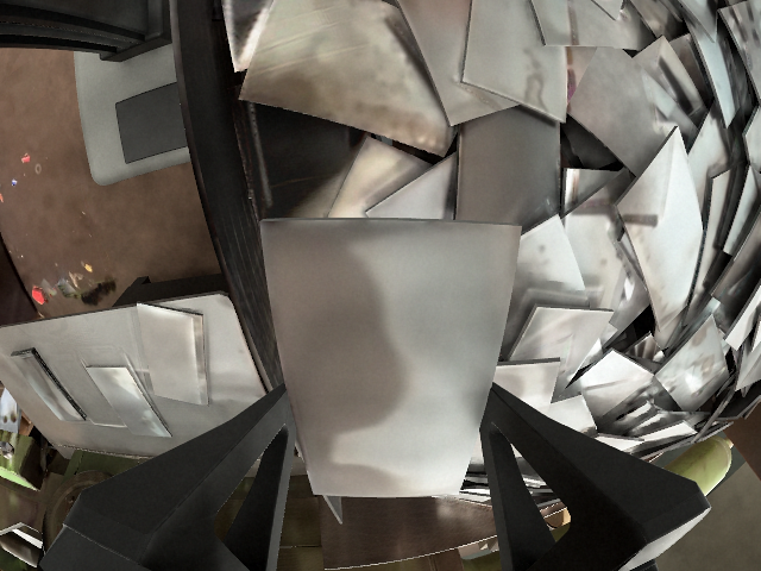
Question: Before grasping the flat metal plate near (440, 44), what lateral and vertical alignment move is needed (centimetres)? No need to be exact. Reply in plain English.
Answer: 2 centimeters to the right and 13 centimeters up.

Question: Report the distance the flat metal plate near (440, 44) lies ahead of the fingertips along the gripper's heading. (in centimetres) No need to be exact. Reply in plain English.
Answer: 7 centimeters forward.

